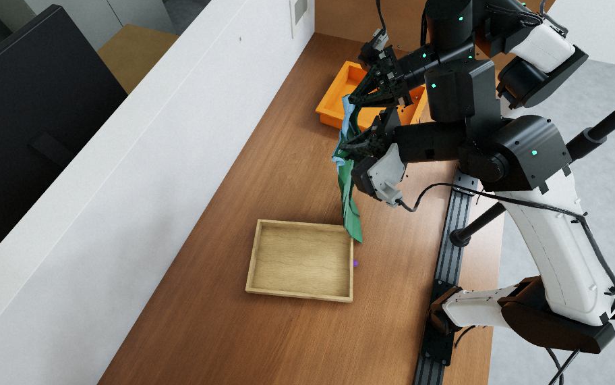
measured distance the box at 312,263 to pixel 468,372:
46.8 cm
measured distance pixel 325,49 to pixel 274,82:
34.5 cm
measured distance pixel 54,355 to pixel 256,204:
59.1 cm
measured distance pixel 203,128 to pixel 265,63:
37.9 cm
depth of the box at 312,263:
85.4 cm
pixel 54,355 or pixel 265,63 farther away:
Pixel 265,63
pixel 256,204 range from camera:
95.3 cm
